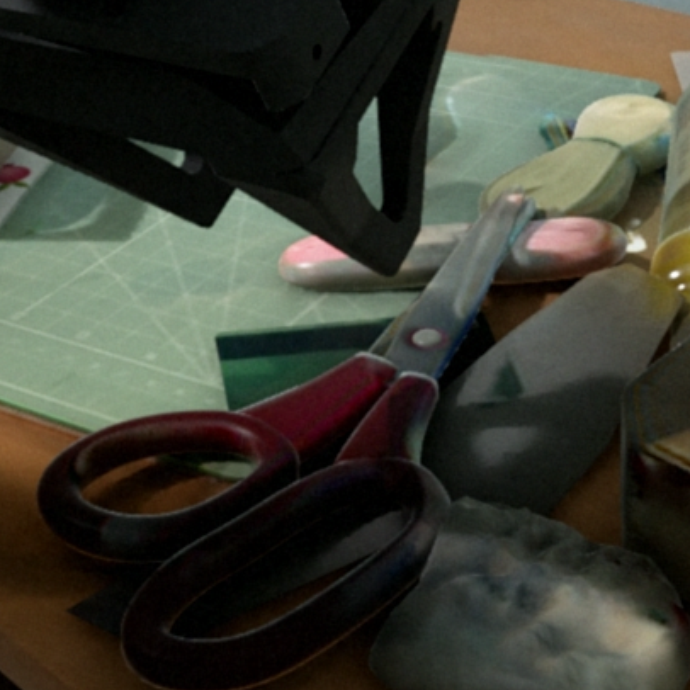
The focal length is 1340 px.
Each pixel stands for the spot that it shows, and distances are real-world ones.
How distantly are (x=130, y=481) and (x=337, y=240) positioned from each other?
0.379 feet

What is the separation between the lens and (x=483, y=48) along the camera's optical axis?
60.7 cm

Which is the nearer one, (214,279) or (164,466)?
(164,466)

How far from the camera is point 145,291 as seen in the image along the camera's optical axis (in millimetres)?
424

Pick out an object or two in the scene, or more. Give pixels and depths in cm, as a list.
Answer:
- long scissors (277, 500): 31.3 cm

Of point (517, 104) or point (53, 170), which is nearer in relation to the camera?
point (53, 170)

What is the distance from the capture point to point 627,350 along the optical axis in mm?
364

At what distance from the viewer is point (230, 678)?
0.27 metres

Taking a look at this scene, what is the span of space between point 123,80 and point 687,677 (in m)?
0.16

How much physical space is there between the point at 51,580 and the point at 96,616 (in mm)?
21

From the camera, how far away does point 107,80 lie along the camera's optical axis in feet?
0.74

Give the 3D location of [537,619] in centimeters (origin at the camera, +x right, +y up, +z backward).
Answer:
(4.0, -5.7, -27.9)

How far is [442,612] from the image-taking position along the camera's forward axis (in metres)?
0.28

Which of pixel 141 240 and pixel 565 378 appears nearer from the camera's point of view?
pixel 565 378

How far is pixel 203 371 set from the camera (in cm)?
38.3

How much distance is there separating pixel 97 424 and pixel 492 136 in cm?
21.8

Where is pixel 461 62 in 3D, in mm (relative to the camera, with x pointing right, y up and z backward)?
(51, 123, -583)

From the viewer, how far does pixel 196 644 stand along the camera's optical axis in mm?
274
